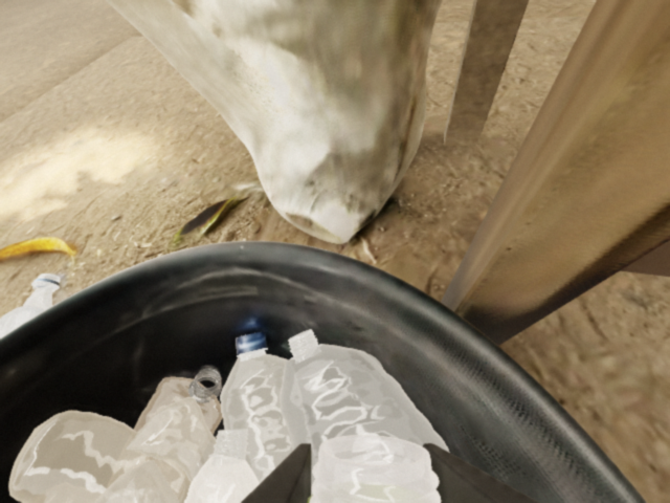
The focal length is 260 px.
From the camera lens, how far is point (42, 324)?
234 millimetres

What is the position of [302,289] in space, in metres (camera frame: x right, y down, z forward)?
(-0.030, 0.035, 0.243)

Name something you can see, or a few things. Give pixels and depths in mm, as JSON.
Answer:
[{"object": "uncapped bottle", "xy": [173, 425], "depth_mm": 243}]

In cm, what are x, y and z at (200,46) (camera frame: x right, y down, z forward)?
(-10.8, -16.4, 21.2)

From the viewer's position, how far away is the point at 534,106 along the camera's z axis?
0.537 m

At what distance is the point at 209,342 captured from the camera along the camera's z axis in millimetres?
305

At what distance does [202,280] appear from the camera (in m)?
0.259

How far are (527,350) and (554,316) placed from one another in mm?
59

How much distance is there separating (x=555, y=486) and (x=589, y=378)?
21.6 centimetres

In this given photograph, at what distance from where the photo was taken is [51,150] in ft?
2.381

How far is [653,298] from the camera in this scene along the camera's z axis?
32.0 cm

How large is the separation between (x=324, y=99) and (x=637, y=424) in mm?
450

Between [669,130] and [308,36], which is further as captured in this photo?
[308,36]

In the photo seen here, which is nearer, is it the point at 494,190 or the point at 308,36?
the point at 308,36

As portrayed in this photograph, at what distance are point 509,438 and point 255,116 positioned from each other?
1.115 feet

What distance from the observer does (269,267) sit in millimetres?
241

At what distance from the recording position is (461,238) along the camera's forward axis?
401mm

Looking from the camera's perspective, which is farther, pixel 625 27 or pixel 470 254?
pixel 470 254
